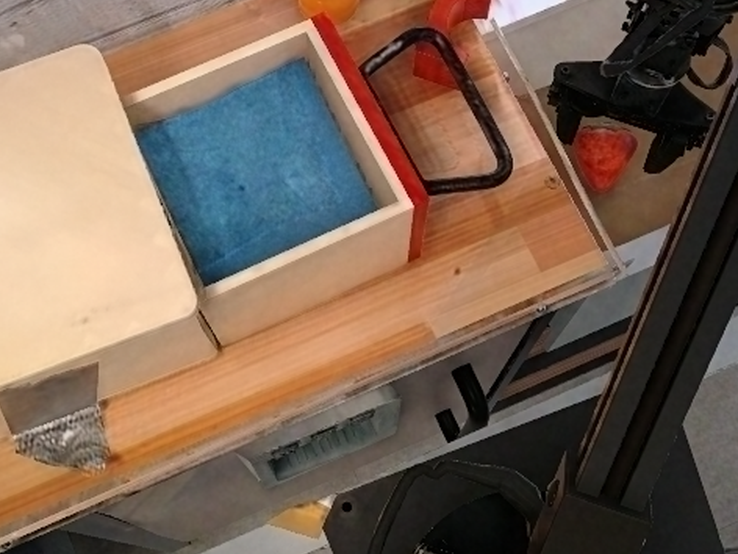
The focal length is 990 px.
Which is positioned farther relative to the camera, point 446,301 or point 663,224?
point 663,224

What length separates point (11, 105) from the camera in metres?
0.474

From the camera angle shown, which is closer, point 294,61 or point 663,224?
point 294,61

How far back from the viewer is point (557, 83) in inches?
24.54

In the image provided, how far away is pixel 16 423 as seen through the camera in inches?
19.98

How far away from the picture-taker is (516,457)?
0.462 meters

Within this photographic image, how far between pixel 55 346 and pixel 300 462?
376mm

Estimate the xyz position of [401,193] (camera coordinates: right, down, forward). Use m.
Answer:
(0.015, -0.040, 0.473)

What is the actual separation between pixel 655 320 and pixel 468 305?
0.281 metres

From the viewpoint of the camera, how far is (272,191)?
525 mm

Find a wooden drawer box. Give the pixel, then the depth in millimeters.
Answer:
(27, 197), 459 millimeters

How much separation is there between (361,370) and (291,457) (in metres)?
0.272

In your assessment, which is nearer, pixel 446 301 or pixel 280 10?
pixel 446 301

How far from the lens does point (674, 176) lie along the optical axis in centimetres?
69.5

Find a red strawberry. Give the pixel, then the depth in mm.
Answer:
[613, 143], 650 mm

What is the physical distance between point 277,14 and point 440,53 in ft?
0.375

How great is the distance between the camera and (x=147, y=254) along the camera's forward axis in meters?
0.451

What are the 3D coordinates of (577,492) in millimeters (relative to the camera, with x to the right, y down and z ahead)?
(61, 63, 292)

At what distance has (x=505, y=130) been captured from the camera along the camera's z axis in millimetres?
581
